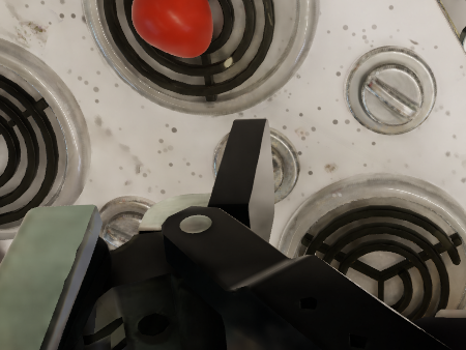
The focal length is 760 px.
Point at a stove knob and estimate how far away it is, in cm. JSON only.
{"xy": [397, 97], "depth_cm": 42.6}
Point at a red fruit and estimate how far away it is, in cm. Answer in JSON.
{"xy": [184, 31], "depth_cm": 38.4}
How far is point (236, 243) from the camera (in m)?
0.109
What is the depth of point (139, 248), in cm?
11.8
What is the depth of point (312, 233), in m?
0.478
